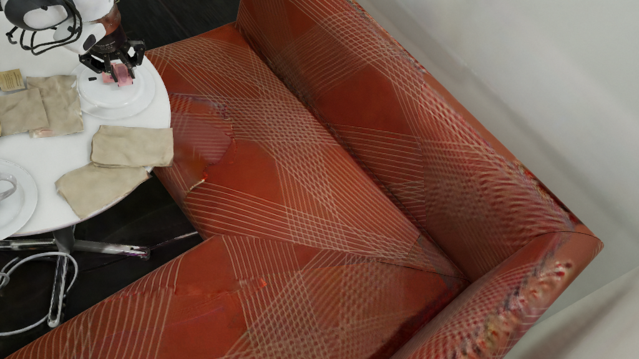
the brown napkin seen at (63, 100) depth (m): 1.20
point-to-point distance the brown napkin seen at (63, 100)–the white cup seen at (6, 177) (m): 0.29
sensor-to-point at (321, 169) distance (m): 1.62
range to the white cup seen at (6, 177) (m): 0.97
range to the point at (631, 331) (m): 0.97
